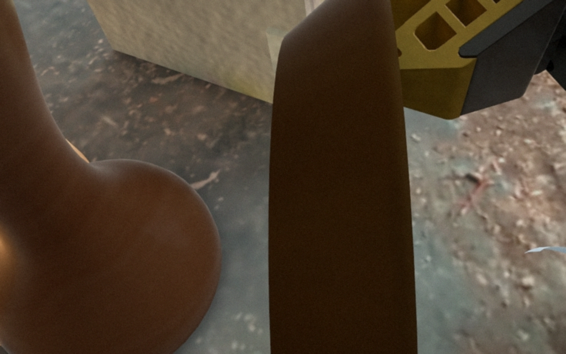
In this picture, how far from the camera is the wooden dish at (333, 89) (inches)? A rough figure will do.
4 inches
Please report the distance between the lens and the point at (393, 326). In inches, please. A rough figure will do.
3 inches
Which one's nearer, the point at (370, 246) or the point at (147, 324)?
the point at (370, 246)
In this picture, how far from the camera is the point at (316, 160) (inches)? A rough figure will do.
4 inches
